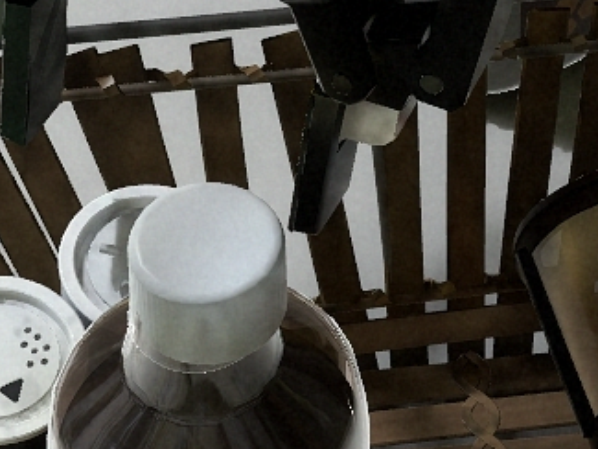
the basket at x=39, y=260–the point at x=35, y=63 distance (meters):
0.104
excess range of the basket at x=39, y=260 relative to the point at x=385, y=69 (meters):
0.128
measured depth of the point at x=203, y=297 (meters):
0.642
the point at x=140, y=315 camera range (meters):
0.656
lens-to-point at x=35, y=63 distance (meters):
0.740
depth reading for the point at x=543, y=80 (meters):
0.829
